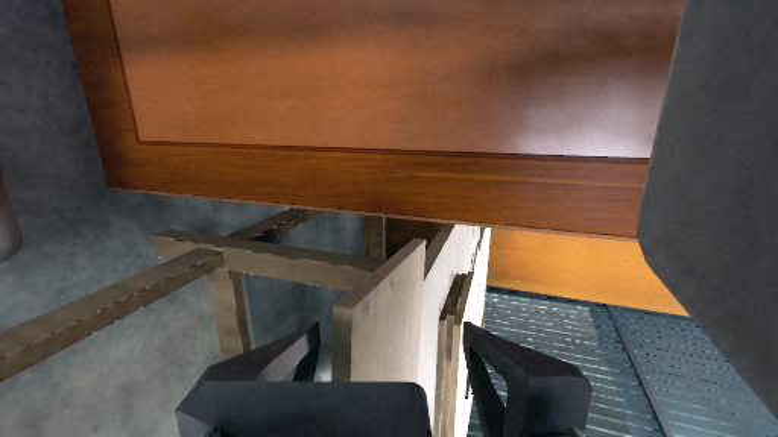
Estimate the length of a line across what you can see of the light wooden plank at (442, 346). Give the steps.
True size ≈ 21.1 cm
Edges: (433, 426), (450, 286)
Size in pixels = sqrt((450 - 433)^2 + (426 - 286)^2) = 141 px
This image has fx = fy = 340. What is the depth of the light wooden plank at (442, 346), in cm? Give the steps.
Depth = focal length * true size / size in pixels = 340 * 21.1 / 141 = 50.9 cm
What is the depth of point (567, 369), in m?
0.108
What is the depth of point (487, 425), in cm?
14.5
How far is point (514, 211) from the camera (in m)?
0.494
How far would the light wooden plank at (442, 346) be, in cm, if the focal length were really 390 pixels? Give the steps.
Depth = focal length * true size / size in pixels = 390 * 21.1 / 141 = 58.4 cm
